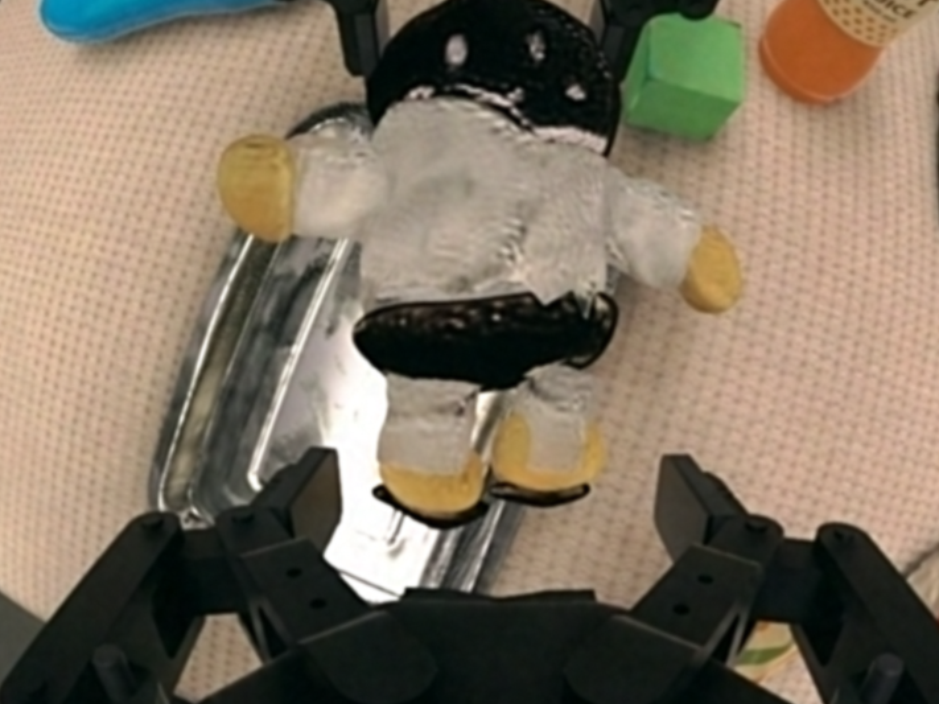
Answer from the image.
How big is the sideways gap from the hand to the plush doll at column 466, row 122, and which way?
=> left 0.8 centimeters
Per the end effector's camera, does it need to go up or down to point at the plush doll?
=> up
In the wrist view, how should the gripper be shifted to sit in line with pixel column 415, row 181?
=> left 2.2 centimeters, up 7.9 centimeters
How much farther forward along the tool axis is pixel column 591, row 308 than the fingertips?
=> 1.7 centimeters
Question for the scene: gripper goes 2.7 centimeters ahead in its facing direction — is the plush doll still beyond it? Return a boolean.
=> false
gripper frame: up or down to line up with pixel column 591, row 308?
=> up
